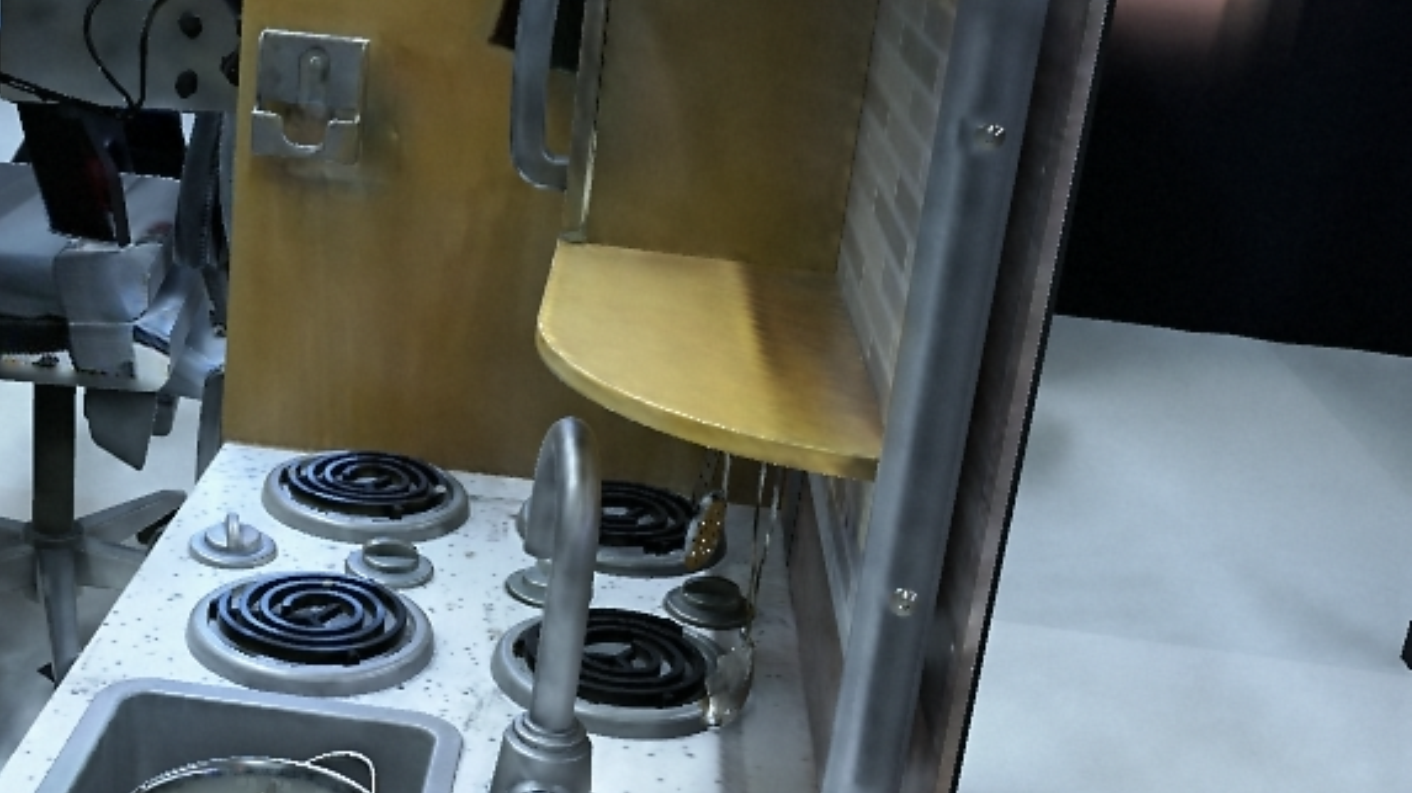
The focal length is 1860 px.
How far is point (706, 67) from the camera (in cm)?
85.9
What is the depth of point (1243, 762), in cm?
218.2
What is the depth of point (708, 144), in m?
0.871
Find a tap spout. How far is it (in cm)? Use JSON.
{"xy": [577, 520], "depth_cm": 76.1}
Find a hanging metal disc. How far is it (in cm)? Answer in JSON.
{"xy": [738, 688], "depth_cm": 83.8}
